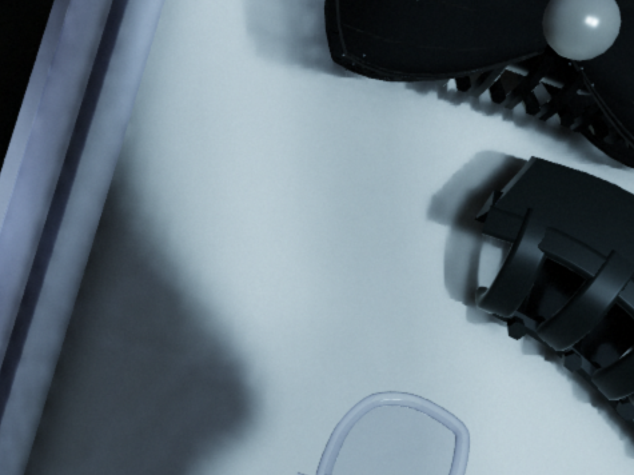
camera range to the spot at pixel (40,12): 7.9 in
depth order the spot at pixel (28,128) vs the spot at pixel (86,424) - farther: The spot at pixel (86,424)
the spot at pixel (507,424) depth: 7.7 in
